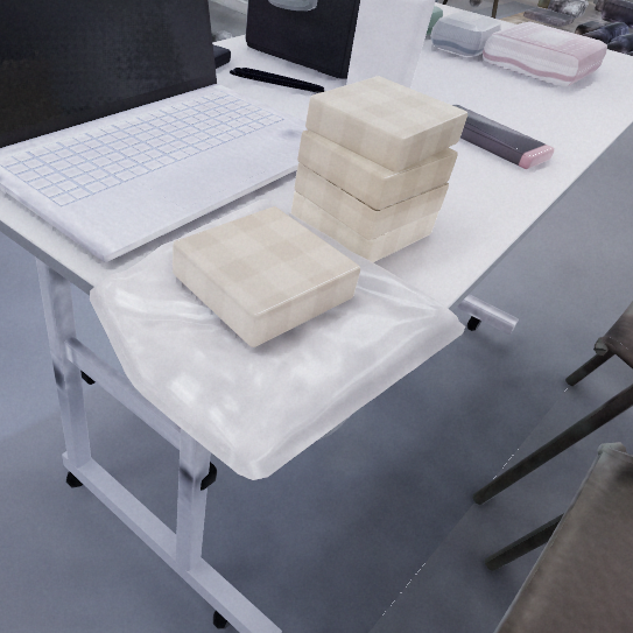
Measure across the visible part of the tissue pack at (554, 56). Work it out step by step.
True size ≈ 19.7 cm
Opposite edges: (487, 38), (598, 68)
Apparent size = sqrt((598 - 487)^2 + (68 - 38)^2) = 115 px
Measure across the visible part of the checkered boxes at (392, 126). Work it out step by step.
True size ≈ 12.3 cm
Opposite edges: (313, 94), (446, 148)
Apparent size = sqrt((446 - 313)^2 + (148 - 94)^2) = 144 px
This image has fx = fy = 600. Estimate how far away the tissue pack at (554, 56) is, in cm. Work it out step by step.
Distance from the camera = focal length * true size / apparent size = 600 * 19.7 / 115 = 102.8 cm
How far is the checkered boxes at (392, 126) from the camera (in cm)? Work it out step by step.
Distance from the camera = focal length * true size / apparent size = 600 * 12.3 / 144 = 51.2 cm
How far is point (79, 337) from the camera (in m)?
1.39
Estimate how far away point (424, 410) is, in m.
1.32
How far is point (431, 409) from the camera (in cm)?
132.2
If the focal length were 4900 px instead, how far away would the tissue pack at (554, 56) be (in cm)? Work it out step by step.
Distance from the camera = focal length * true size / apparent size = 4900 * 19.7 / 115 = 839.4 cm
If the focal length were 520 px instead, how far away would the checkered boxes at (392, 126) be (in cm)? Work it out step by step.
Distance from the camera = focal length * true size / apparent size = 520 * 12.3 / 144 = 44.4 cm
